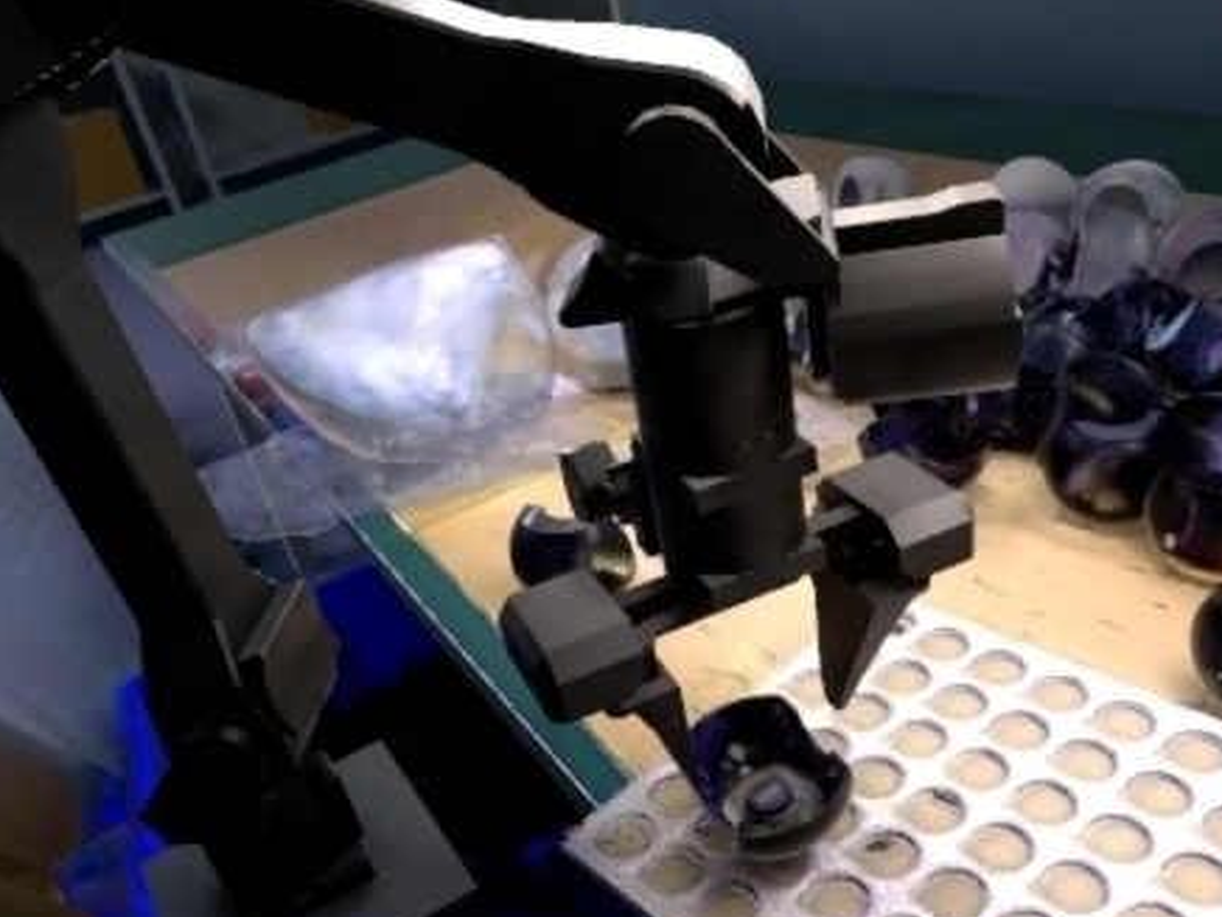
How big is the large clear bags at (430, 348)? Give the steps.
Actual size ≈ 23.5 cm
Edges: (286, 405), (543, 304)
Size in pixels = √((543 − 286)² + (405 − 304)²) = 276 px
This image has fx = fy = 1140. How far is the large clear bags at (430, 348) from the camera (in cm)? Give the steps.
Distance from the camera = focal length × actual size ÷ size in pixels = 1140 × 23.5 ÷ 276 = 97.1 cm
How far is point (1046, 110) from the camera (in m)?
1.47
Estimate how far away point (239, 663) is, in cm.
46.6
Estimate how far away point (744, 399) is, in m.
0.38
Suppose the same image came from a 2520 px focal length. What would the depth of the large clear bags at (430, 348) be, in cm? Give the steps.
Distance from the camera = focal length × actual size ÷ size in pixels = 2520 × 23.5 ÷ 276 = 214.6 cm
